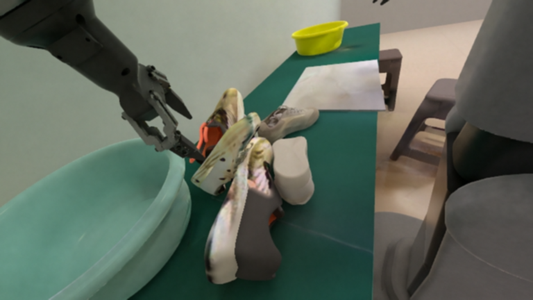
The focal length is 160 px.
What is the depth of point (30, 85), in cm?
39.5
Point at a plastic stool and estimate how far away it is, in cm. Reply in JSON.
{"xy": [436, 108], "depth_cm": 92.2}
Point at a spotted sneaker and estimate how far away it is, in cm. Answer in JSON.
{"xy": [212, 182], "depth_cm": 38.2}
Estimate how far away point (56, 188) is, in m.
0.37
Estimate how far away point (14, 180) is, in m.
0.40
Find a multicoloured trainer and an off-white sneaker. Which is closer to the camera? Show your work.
Multicoloured trainer: pixel (243, 257), depth ≈ 21.6 cm
Off-white sneaker: pixel (291, 173), depth ≈ 29.3 cm
Depths: 21.6 < 29.3
Closer to the camera: multicoloured trainer
